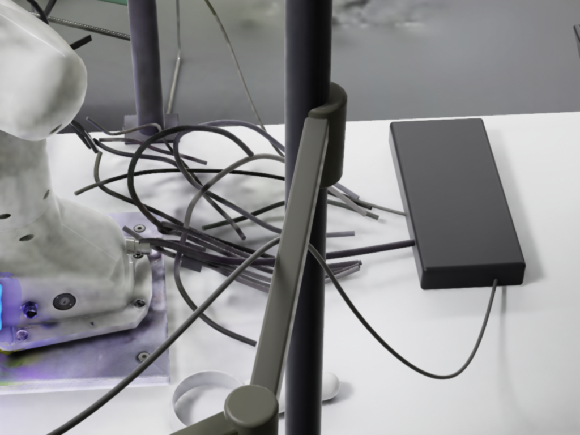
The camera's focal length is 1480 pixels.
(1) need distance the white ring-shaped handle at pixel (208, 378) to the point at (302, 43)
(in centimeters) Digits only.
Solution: 60
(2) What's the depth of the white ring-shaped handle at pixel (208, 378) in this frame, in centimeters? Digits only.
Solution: 157
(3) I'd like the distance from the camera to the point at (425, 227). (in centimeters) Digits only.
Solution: 172
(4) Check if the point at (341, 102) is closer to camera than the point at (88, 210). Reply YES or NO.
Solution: YES
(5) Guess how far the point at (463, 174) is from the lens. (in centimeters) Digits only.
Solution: 180
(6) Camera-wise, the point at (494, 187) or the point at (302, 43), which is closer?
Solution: point at (302, 43)
